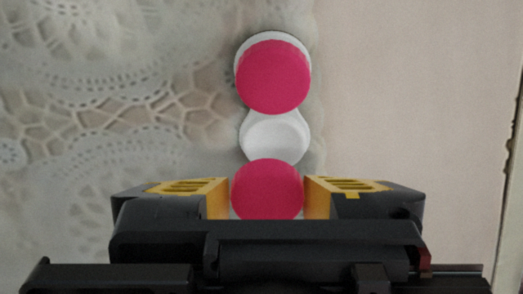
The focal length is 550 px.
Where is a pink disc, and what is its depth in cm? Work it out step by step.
Position in the image: (261, 195)
Endpoints: (230, 189), (303, 189)
Size in the image = 303 - 230 = 73 px
Real size ≈ 2.7 cm
Depth = focal length * real size / size in the image = 550 * 2.7 / 73 = 20.3 cm
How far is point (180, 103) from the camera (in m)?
0.226
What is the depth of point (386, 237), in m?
0.120
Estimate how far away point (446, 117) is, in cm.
22.9
